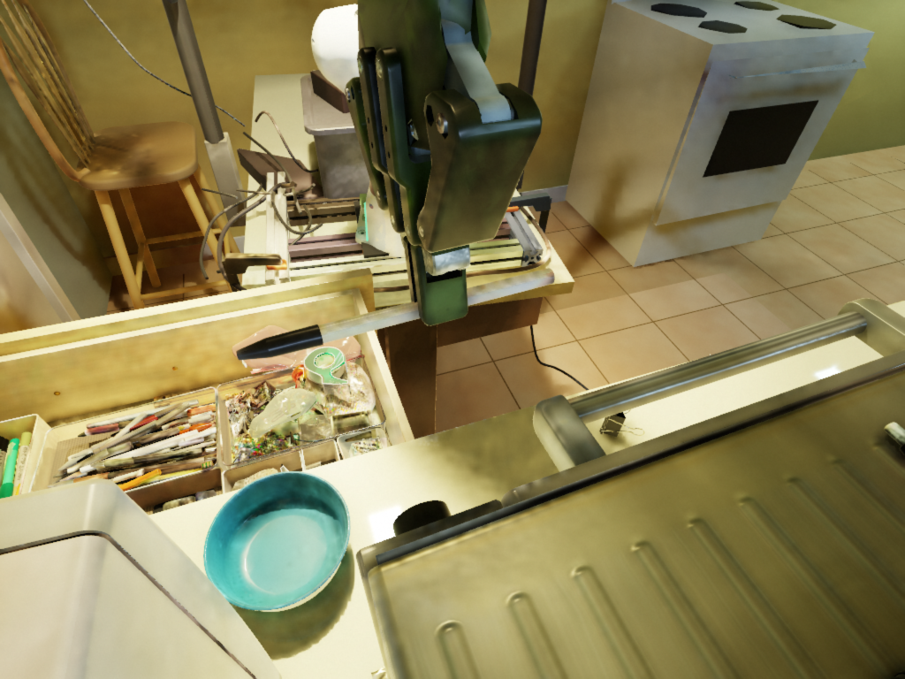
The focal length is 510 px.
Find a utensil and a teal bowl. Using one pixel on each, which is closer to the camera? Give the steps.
Utensil: pixel (306, 339), depth ~ 21.0 cm
Teal bowl: pixel (271, 551), depth ~ 44.8 cm
Comparison: 21.0 < 44.8
Answer: utensil
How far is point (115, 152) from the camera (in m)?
1.56
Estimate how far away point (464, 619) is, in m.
0.19
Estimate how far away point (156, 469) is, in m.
0.66
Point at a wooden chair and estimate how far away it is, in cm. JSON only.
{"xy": [108, 156], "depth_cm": 154.3}
